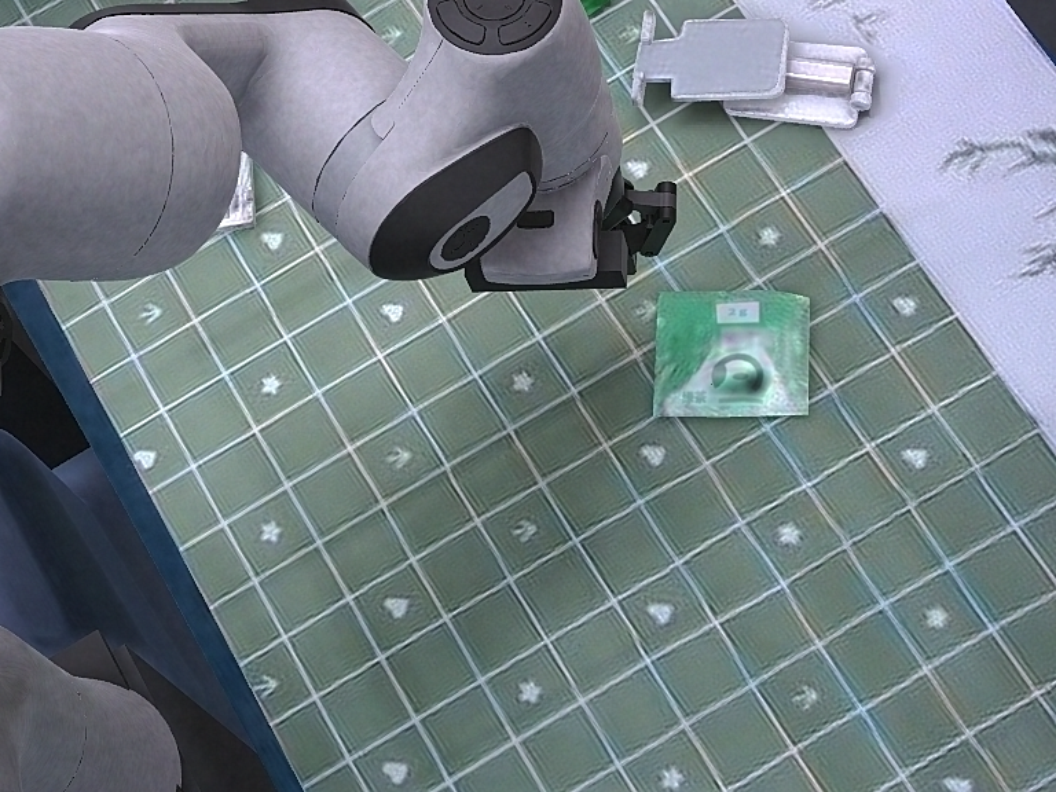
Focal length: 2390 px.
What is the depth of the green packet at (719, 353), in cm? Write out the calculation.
Real size ≈ 10.1 cm
Edge pixels: (655, 353), (808, 353)
Apparent size = 808 - 655 = 153 px
Distance from the camera = focal length × real size / apparent size = 2390 × 10.1 / 153 = 157.8 cm
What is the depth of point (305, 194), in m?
1.263
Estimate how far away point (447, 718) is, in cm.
153.4
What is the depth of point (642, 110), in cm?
166.7
